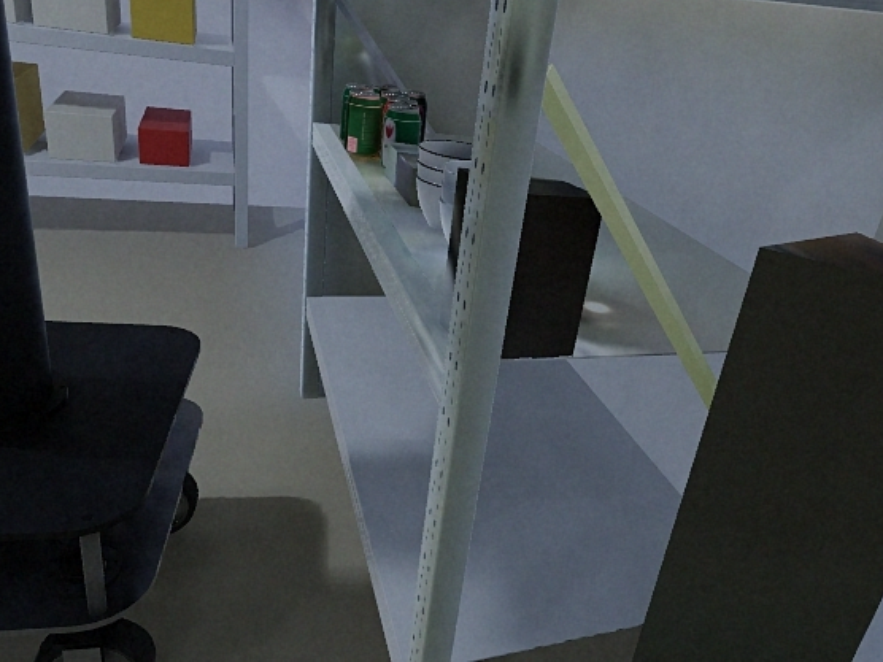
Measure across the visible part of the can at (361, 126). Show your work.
Real span ≈ 12.0 cm
Endpoints: (360, 156), (364, 90)
Span in the image = √((364 − 360)² + (156 − 90)²) = 66 px
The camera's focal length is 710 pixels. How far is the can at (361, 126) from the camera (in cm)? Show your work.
Distance = focal length × real span / span in the image = 710 × 12.0 / 66 = 129.1 cm
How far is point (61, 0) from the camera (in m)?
2.23
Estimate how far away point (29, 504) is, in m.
0.83
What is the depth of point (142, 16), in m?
2.33
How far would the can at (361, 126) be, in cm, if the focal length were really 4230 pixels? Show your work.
Distance = focal length × real span / span in the image = 4230 × 12.0 / 66 = 769.1 cm
